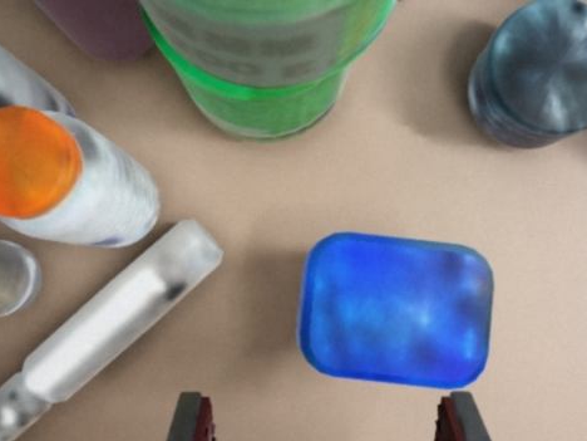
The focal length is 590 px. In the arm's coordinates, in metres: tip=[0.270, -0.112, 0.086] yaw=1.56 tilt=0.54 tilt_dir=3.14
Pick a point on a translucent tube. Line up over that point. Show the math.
Translucent tube: pixel (63, 348)
Going straight down, the gripper lands at: (313, 353)
Offset right in the image ≈ -0.111 m
Offset up in the image ≈ 0.006 m
Image right, in the arm's axes = (cos(yaw), sin(yaw)) = (cos(1.56), sin(1.56)) = (0.011, 1.000)
Image up, in the arm's axes = (-sin(yaw), cos(yaw)) = (-1.000, 0.011)
Move = offset right × image right + offset up × image up = -0.111 × (0.011, 1.000) + 0.006 × (-1.000, 0.011) = (-0.007, -0.111) m
Target = tip + move = (0.270, -0.112) + (-0.007, -0.111) = (0.263, -0.223) m
Length of the move = √((-0.007)² + (-0.111)²) = 0.111 m
Lined up to begin with (within 0.02 m)? 0.111 ≥ 0.02, so no
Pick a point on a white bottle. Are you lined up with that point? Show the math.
White bottle: pixel (112, 200)
Going straight down, the gripper lands at: (313, 353)
Offset right in the image ≈ -0.074 m
Offset up in the image ≈ 0.064 m
Image right, in the arm's axes = (cos(yaw), sin(yaw)) = (cos(1.56), sin(1.56)) = (0.011, 1.000)
Image up, in the arm's axes = (-sin(yaw), cos(yaw)) = (-1.000, 0.011)
Move = offset right × image right + offset up × image up = -0.074 × (0.011, 1.000) + 0.064 × (-1.000, 0.011) = (-0.065, -0.073) m
Target = tip + move = (0.270, -0.112) + (-0.065, -0.073) = (0.205, -0.185) m
Length of the move = √((-0.065)² + (-0.073)²) = 0.098 m
Lined up (within 0.02 m)? 0.098 ≥ 0.02, so no
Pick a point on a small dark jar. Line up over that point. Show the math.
Small dark jar: pixel (497, 126)
Going straight down, the gripper lands at: (313, 353)
Offset right in the image ≈ 0.083 m
Offset up in the image ≈ 0.105 m
Image right, in the arm's axes = (cos(yaw), sin(yaw)) = (cos(1.56), sin(1.56)) = (0.011, 1.000)
Image up, in the arm's axes = (-sin(yaw), cos(yaw)) = (-1.000, 0.011)
Move = offset right × image right + offset up × image up = 0.083 × (0.011, 1.000) + 0.105 × (-1.000, 0.011) = (-0.104, 0.084) m
Target = tip + move = (0.270, -0.112) + (-0.104, 0.084) = (0.166, -0.028) m
Length of the move = √((-0.104)² + 0.084²) = 0.134 m
Lined up to begin with (within 0.02 m)? 0.134 ≥ 0.02, so no
